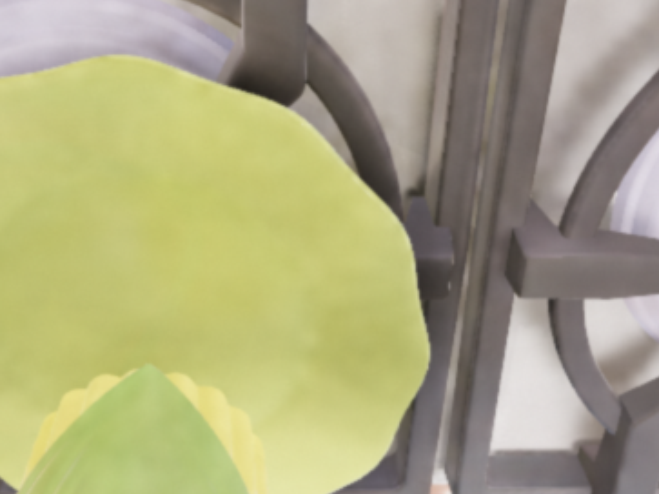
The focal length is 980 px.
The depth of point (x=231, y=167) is 15.1 centimeters.
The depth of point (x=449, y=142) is 17.1 centimeters.
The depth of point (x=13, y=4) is 16.2 centimeters.
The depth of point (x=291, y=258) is 16.1 centimeters.
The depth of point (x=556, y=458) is 22.5 centimeters.
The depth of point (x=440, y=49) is 17.2 centimeters.
